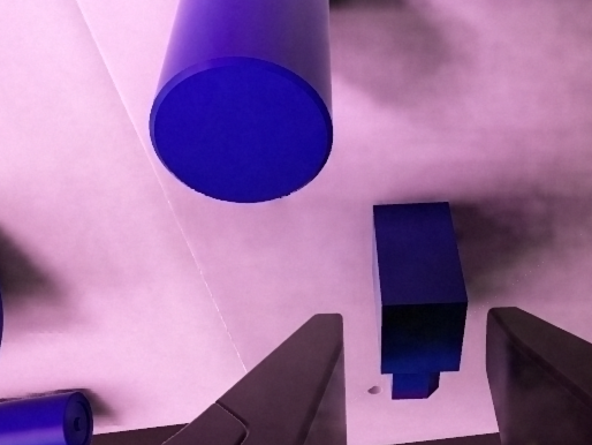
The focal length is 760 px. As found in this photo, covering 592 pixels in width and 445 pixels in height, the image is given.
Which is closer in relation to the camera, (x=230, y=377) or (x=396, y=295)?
(x=396, y=295)

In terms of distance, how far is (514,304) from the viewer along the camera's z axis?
0.138 meters

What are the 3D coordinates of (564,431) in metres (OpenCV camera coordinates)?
(0.028, 0.022, 0.079)

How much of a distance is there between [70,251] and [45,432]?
0.161ft

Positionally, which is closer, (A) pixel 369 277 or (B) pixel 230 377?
(A) pixel 369 277

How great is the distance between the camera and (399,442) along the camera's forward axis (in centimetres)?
17.2

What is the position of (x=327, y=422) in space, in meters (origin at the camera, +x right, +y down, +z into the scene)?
(0.004, 0.022, 0.082)

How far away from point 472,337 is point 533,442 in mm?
57

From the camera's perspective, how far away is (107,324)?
16.5 cm

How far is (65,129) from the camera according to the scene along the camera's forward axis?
0.129 meters

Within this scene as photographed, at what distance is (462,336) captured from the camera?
10.9 cm

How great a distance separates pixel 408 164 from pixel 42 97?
5.9 cm

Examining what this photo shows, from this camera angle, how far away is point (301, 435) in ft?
0.225

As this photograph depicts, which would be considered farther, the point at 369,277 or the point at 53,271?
the point at 53,271

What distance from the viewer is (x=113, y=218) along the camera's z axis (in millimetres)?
143

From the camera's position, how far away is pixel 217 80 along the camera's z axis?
6.2 centimetres

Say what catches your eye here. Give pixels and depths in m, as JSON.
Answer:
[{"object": "small blue cylinder", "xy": [0, 440], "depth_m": 0.175}, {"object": "blue rectangular block", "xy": [418, 249], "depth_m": 0.112}, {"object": "blue cylindrical peg", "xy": [245, 9], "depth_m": 0.067}]

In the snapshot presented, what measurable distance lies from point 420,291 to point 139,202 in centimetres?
5.8
